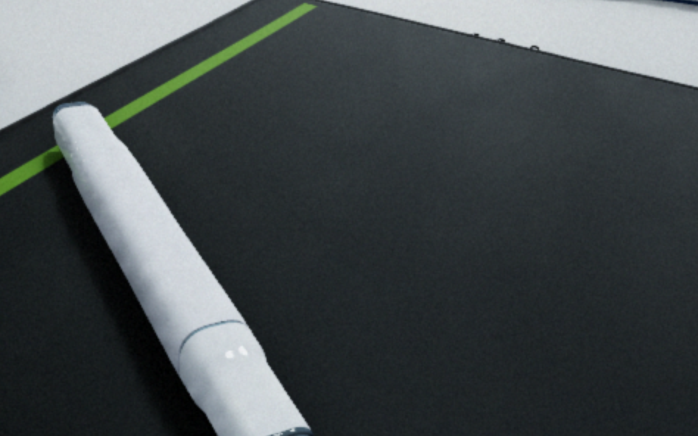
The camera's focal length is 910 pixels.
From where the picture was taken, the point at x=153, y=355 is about 19.7 centimetres away.
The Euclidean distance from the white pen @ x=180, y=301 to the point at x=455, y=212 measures 9.9 centimetres.
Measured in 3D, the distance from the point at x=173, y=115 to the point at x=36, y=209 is 6.8 centimetres.
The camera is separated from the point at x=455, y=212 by 25.9 centimetres.
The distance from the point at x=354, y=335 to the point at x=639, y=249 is 9.1 centimetres.
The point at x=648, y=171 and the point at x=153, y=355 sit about 17.4 centimetres from each other.
